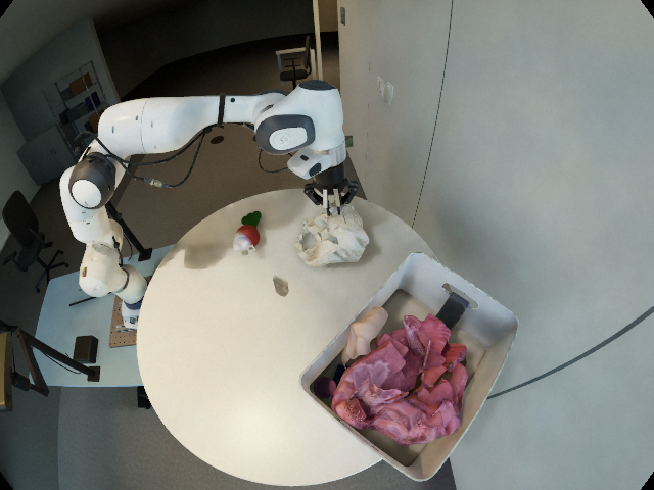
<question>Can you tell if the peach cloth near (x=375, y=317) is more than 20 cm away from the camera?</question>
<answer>Yes.</answer>
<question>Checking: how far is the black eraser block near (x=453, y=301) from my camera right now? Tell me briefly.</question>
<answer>Roughly 54 cm.</answer>
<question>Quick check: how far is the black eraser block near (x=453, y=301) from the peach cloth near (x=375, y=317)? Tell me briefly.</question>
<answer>Around 19 cm, point to point.</answer>
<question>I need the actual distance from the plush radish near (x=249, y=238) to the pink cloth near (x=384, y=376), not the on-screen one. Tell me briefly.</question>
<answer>About 52 cm apart.</answer>
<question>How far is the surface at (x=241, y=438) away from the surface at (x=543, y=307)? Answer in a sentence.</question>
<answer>It's about 82 cm.</answer>
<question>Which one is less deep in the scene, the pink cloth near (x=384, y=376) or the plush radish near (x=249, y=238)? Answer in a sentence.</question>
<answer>It looks like the pink cloth is nearer.</answer>
